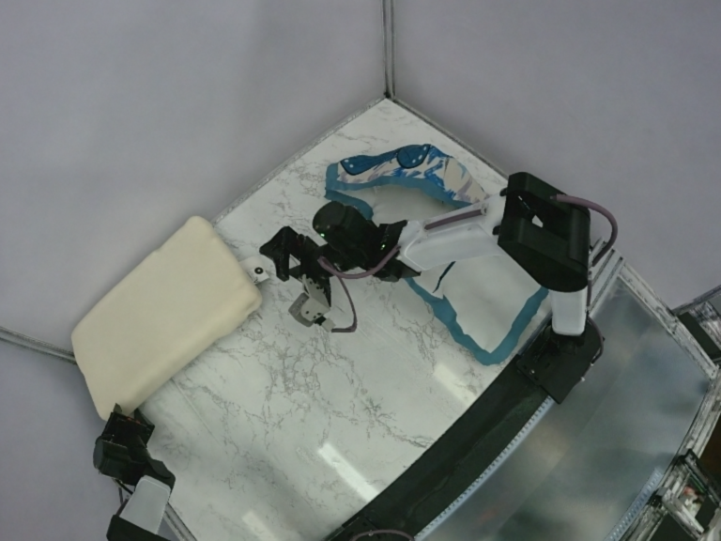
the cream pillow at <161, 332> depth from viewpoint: 66 centimetres.
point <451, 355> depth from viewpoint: 68 centimetres.
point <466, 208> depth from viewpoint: 41 centimetres.
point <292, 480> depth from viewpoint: 61 centimetres.
